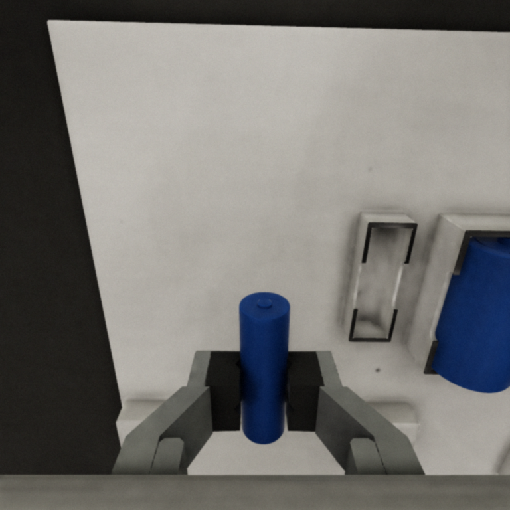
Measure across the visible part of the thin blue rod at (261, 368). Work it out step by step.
True size ≈ 1.4 cm
Edge pixels: (241, 368), (286, 368)
Size in the image = 286 - 241 = 45 px
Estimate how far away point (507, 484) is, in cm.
6.2
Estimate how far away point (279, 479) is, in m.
0.063
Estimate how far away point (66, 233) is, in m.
0.150
